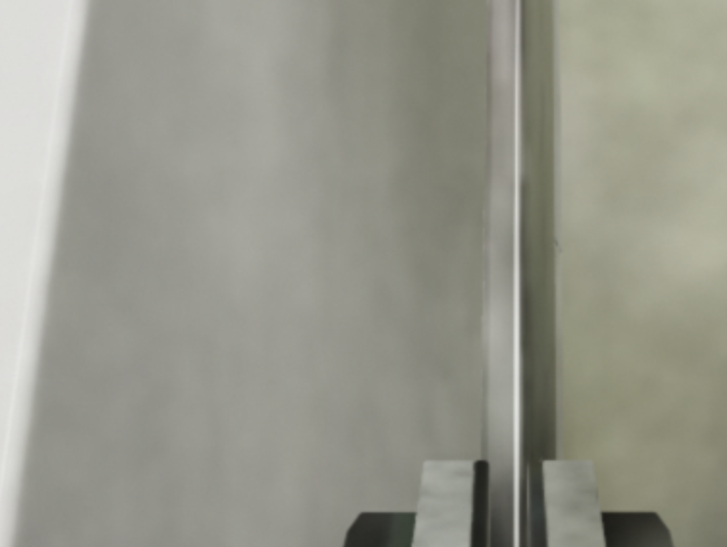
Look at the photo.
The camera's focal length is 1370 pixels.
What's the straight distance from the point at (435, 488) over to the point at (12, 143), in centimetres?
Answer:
Just about 4.5 centimetres.
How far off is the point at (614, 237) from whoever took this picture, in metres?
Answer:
It's about 1.051 metres away.
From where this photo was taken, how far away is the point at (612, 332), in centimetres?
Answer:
Roughly 102.1 centimetres.
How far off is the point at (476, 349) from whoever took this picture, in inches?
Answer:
That's 9.3 inches.
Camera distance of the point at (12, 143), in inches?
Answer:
Somewhere near 4.4 inches.
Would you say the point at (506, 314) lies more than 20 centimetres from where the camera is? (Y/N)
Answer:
N
